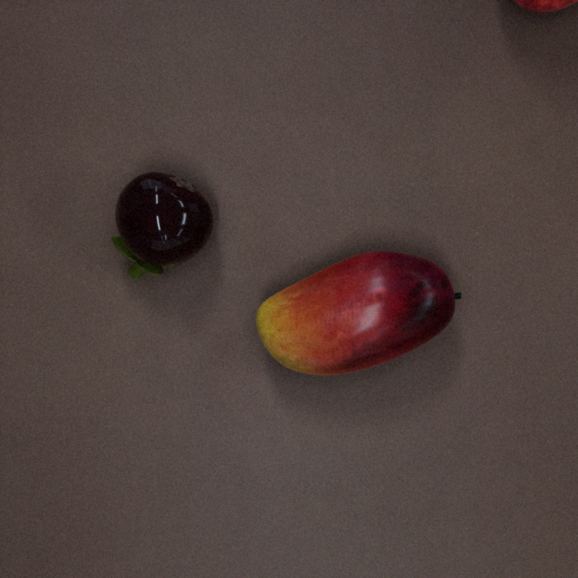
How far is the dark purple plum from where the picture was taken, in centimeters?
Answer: About 63.1 centimeters.
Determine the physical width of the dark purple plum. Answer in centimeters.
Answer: About 6.7 centimeters.
